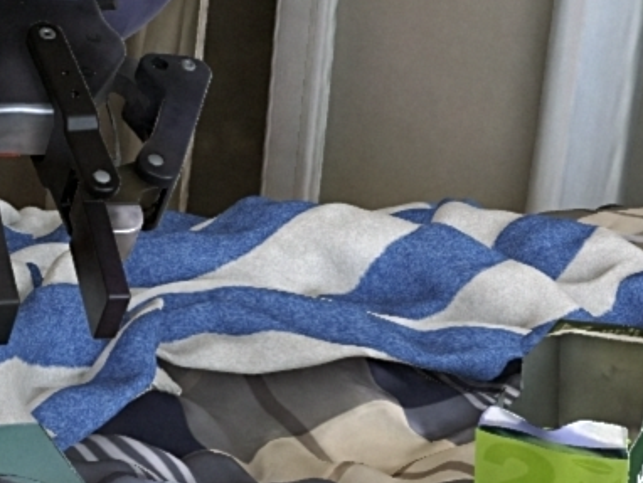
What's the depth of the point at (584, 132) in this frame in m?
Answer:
About 1.95 m.
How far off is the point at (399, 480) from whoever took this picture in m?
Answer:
About 0.80 m.
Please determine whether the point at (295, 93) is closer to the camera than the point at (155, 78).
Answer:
No.
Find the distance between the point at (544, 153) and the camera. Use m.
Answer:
About 1.96 m.
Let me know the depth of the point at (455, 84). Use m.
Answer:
About 2.11 m.
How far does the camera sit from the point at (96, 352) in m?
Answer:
About 0.83 m.
